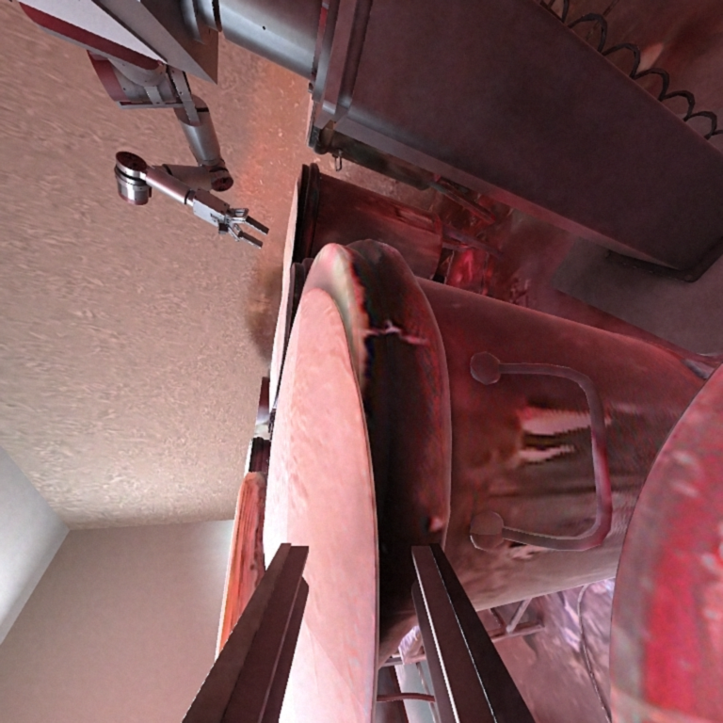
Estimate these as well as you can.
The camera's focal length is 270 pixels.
What's the depth of pixel x=564, y=82 in this frame? Give it in cm. 33.2 centimeters.
How do pixel x=434, y=645 and pixel x=696, y=611 compare, which is closer to the camera? Pixel x=434, y=645.
What is the distance between pixel x=696, y=611 and pixel x=434, y=645, measured point to point? Give it in cm. 11.9 centimeters.
